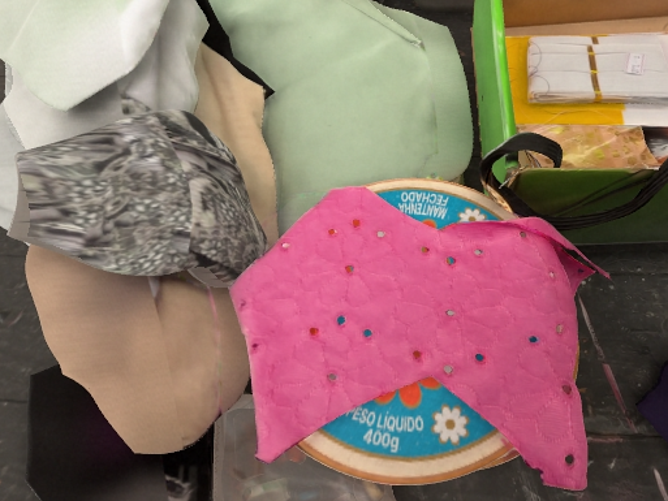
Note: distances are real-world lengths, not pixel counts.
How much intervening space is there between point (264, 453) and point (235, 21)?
12.36 inches

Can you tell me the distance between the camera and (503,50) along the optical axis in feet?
0.598

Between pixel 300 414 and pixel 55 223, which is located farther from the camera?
pixel 55 223

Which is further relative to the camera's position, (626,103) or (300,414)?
(626,103)

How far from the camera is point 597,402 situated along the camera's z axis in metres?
0.196

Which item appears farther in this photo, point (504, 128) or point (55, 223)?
point (55, 223)

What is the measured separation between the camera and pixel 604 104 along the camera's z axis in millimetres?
247

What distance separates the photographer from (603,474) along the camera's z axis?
0.588 feet

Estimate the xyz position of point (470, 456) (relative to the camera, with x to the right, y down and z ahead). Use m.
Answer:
(0.049, 0.074, 0.124)

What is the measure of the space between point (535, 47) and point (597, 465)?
0.295 meters

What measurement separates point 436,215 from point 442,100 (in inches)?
4.55

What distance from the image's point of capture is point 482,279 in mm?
154

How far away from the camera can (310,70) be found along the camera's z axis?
268 millimetres

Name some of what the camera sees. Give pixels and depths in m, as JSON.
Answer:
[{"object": "grey patterned fabric", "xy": [167, 197], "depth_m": 0.182}, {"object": "black strap", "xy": [508, 203], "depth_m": 0.165}]

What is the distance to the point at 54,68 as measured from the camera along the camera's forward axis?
8.88 inches

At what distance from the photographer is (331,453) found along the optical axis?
0.135m

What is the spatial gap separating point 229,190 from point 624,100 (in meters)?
0.272

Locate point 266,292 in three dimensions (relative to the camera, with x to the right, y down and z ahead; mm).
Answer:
(-28, 19, 173)
